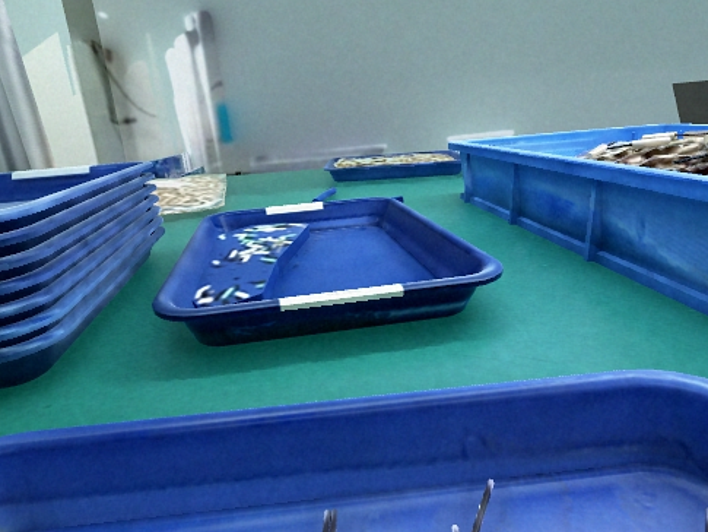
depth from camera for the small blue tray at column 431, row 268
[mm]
About 277 mm
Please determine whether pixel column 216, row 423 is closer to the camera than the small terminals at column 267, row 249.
Yes
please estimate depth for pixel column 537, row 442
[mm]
About 125 mm
